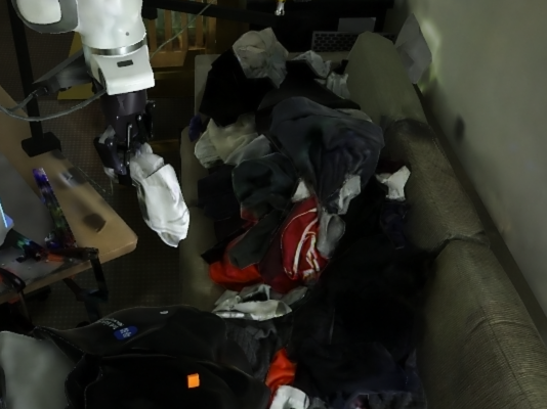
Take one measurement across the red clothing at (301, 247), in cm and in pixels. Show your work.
Physical size ≈ 22.3 cm
Edges: (274, 290), (319, 221)
Size in the image = √((319 − 274)² + (290 − 221)²) = 82 px
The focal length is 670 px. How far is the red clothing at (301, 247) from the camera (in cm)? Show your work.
Depth = focal length × physical size ÷ size in the image = 670 × 22.3 ÷ 82 = 182.2 cm
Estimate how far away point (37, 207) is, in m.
1.545
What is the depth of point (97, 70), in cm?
88.4
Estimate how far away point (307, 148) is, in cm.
190.0
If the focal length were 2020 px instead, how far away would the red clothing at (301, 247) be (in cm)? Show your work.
Depth = focal length × physical size ÷ size in the image = 2020 × 22.3 ÷ 82 = 549.3 cm
